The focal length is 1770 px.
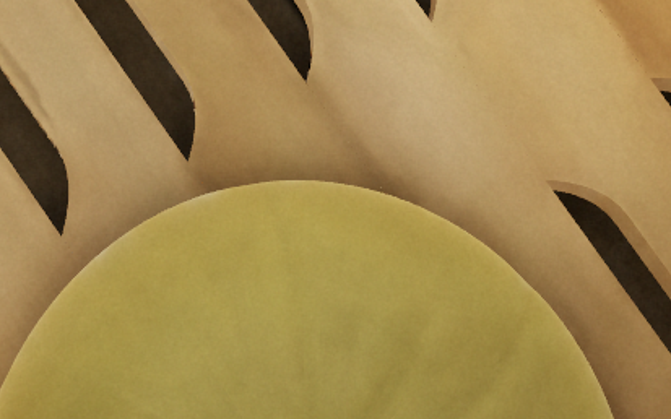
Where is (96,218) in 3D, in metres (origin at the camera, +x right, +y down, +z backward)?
(-0.023, 0.001, -0.168)

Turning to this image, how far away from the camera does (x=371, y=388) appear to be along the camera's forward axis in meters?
0.130

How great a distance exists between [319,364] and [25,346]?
29 mm

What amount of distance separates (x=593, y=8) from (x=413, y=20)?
1.8 centimetres

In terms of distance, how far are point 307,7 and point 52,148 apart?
39 mm

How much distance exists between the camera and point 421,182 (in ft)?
0.559

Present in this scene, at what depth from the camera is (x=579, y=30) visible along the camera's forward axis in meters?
0.174

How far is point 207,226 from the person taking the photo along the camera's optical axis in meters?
0.140

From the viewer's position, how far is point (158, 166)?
16.9 centimetres

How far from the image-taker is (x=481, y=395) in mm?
134

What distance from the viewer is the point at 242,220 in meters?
0.140

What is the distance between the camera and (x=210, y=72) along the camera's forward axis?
0.170 metres

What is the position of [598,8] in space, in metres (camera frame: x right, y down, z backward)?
(0.025, -0.019, -0.174)

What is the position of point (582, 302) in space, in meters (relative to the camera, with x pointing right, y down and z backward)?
(0.023, 0.009, -0.170)

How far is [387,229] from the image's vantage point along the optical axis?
0.460ft
